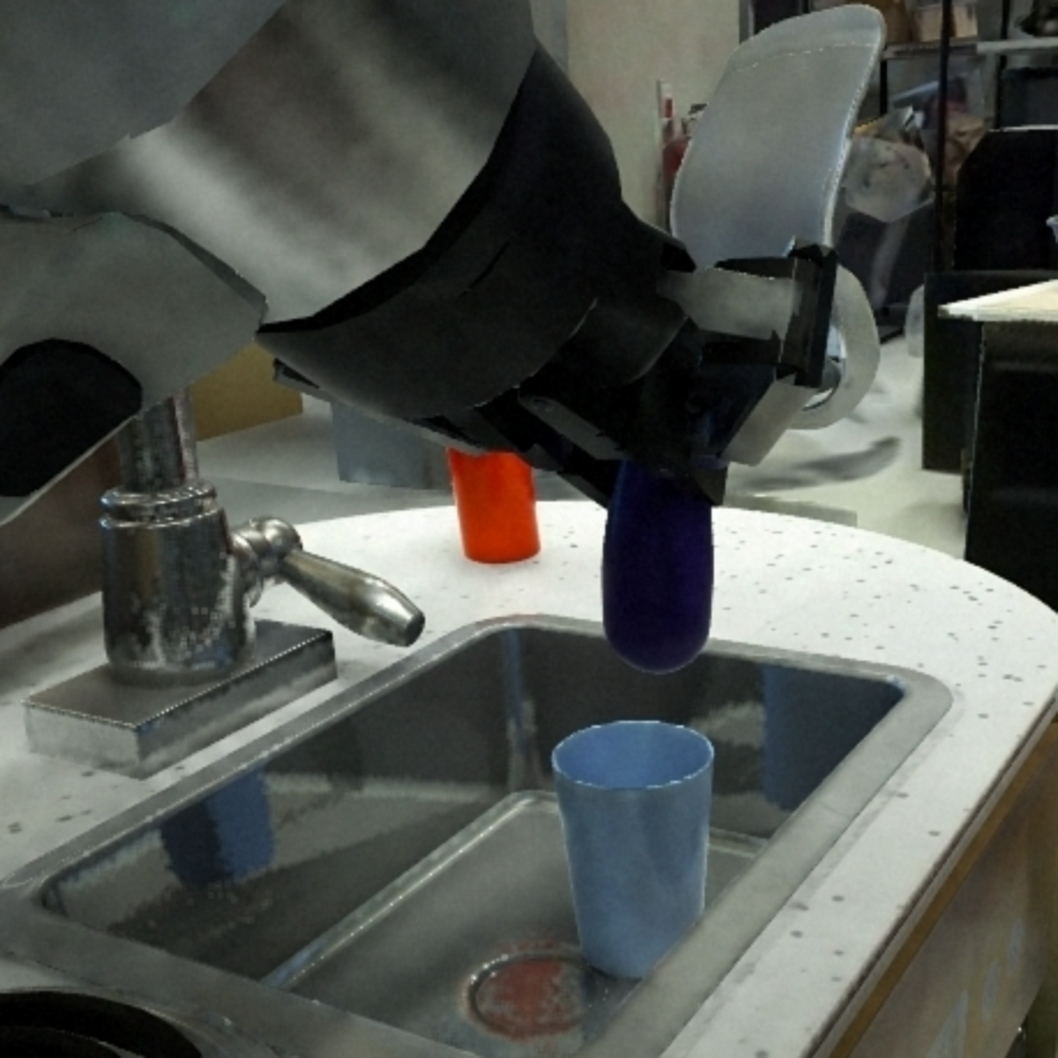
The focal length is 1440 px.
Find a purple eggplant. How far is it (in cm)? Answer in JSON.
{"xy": [675, 617], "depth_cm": 37.1}
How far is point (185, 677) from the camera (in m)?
0.45
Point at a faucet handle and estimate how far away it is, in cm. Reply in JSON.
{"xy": [389, 606], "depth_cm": 47.3}
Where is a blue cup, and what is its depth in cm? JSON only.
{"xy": [636, 777], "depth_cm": 45.5}
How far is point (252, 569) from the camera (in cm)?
46.9
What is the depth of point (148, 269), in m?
0.19
